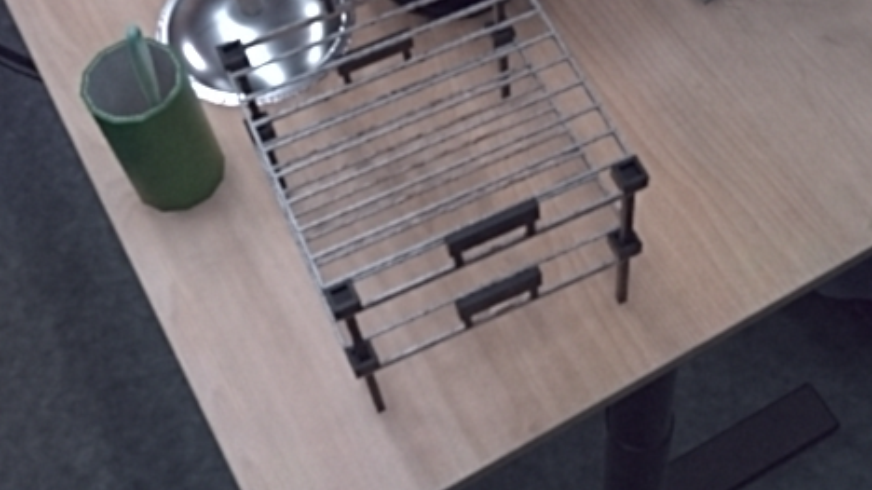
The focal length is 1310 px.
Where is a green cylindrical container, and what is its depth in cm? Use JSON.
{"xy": [161, 149], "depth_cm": 83.0}
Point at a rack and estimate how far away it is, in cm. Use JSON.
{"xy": [492, 297], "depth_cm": 73.5}
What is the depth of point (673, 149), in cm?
90.0
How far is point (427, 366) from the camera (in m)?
0.828
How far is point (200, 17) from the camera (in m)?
0.958
